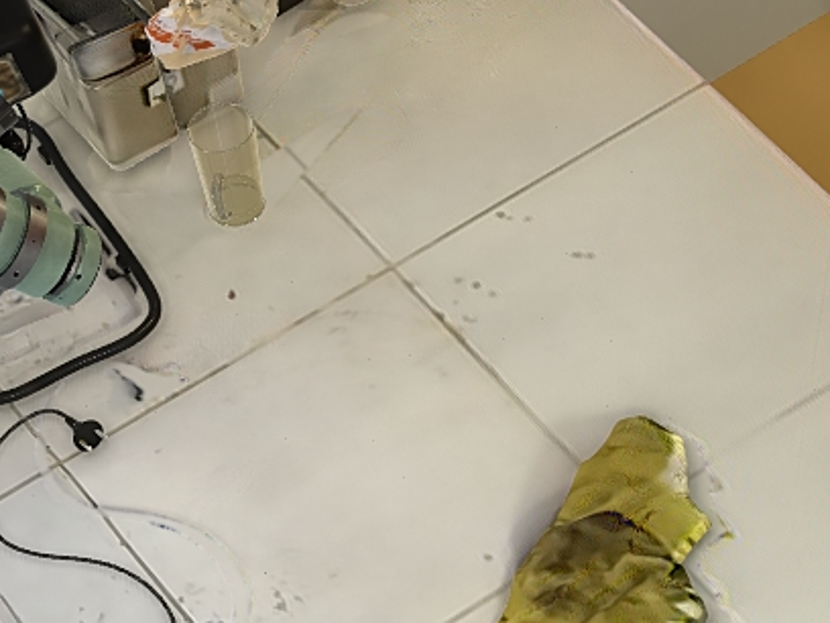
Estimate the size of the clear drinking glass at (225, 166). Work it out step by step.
Real size ≈ 13.2 cm
Edges: (217, 101), (233, 225)
Apparent size = √((233 − 217)² + (225 − 101)²) = 125 px
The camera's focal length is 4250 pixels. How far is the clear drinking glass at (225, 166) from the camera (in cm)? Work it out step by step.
Depth = focal length × real size / apparent size = 4250 × 13.2 / 125 = 448.8 cm
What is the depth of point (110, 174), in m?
4.442
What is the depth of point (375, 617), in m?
4.005
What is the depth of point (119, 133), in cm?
439.8
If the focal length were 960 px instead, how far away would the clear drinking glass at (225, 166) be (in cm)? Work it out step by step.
Depth = focal length × real size / apparent size = 960 × 13.2 / 125 = 101.4 cm
